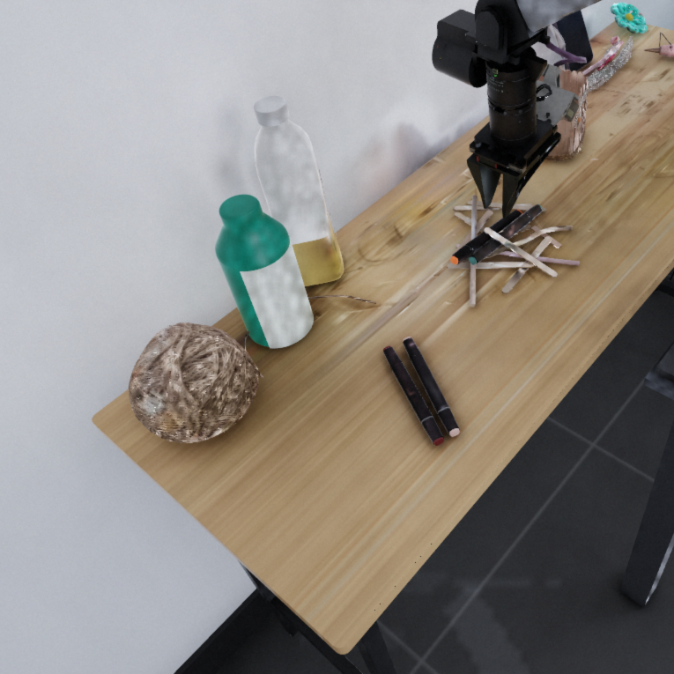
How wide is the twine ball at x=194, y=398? 0.126 meters.
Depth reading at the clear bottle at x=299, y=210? 0.812 meters.
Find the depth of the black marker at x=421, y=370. 0.776 meters.
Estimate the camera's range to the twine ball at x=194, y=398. 0.686 meters.
